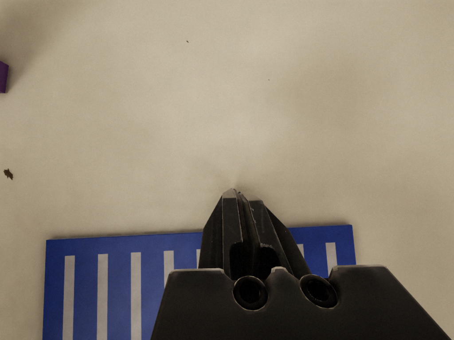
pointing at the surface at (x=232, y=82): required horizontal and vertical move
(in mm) left: 0, then up: 63
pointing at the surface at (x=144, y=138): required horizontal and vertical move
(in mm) left: 60, then up: 29
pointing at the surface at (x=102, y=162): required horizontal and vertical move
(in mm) left: 87, then up: 15
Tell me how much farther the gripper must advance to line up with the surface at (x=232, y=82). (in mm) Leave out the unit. 46
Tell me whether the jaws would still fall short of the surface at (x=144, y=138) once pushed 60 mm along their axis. No
